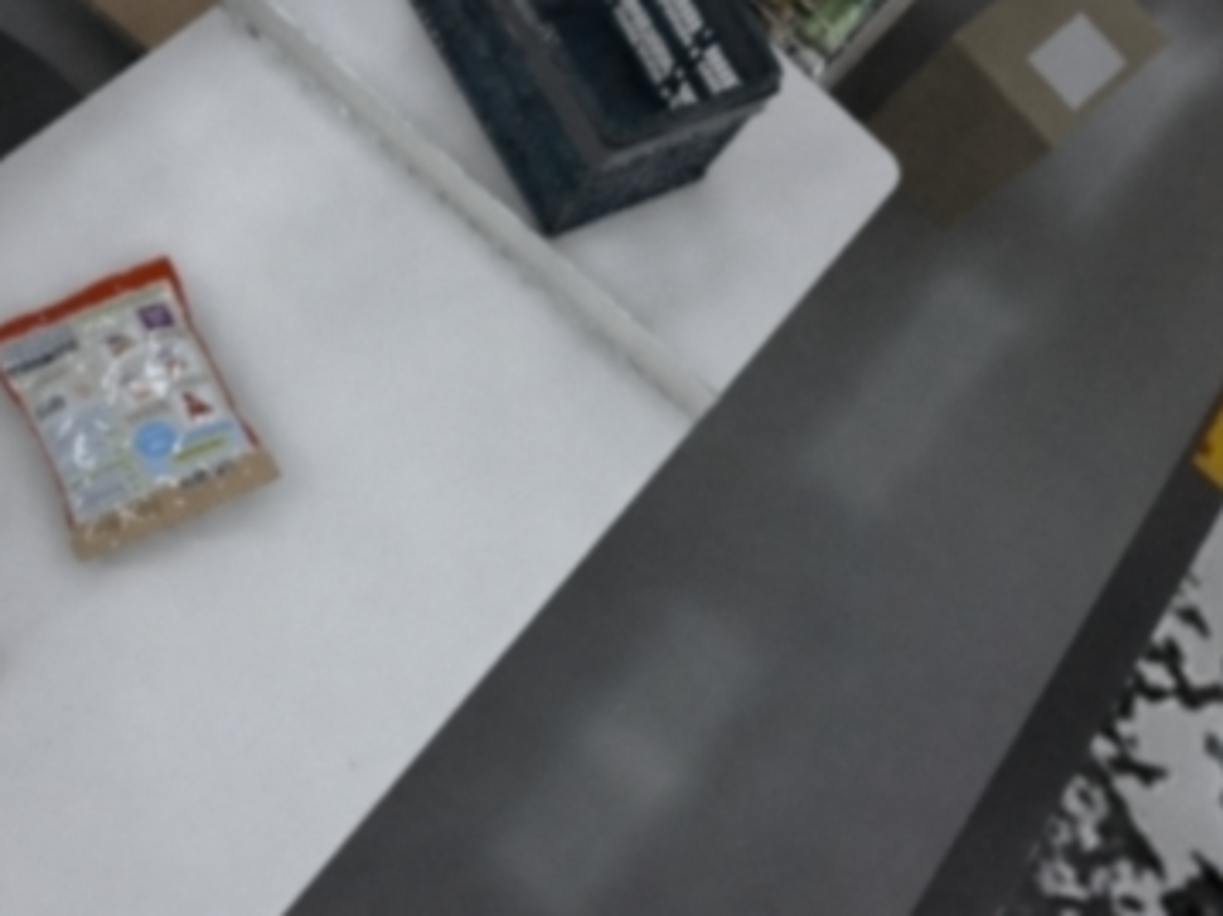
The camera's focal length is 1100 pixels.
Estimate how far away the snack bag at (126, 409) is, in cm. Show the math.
Physical size ~ 21.5 cm
Endpoints: (71, 293), (180, 520)
Size in the image = sqrt((180 - 71)**2 + (520 - 293)**2) = 252 px
Distance from the camera = focal length * physical size / size in the image = 1100 * 21.5 / 252 = 93.8 cm
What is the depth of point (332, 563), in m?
0.926
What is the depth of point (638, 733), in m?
1.755
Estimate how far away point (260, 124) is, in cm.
102.0
